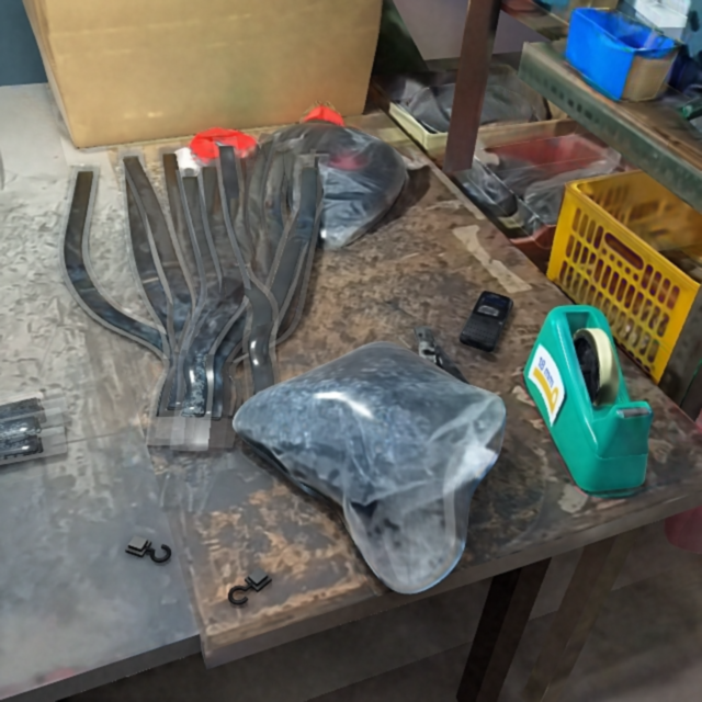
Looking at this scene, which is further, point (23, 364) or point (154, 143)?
point (154, 143)

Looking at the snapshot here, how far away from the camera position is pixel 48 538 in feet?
2.57

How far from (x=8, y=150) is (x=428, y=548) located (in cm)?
103.4

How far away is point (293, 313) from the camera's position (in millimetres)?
1056

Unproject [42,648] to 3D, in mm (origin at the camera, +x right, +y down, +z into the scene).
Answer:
(-268, 259, 697)

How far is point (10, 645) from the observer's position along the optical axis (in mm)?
698

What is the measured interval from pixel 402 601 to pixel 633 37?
0.75 metres

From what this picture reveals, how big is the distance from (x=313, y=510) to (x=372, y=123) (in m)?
0.94

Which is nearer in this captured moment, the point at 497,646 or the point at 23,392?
the point at 23,392

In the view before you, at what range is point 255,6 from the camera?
4.327ft

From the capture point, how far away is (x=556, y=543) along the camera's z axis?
0.82 meters

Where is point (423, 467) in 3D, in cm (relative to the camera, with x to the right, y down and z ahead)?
(7.0, 11.3, 77.3)

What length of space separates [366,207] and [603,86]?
39.0 cm

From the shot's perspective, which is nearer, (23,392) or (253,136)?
(23,392)

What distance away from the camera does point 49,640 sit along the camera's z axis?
70.4 centimetres

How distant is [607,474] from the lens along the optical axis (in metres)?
0.84

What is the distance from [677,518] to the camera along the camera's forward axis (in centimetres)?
112.0

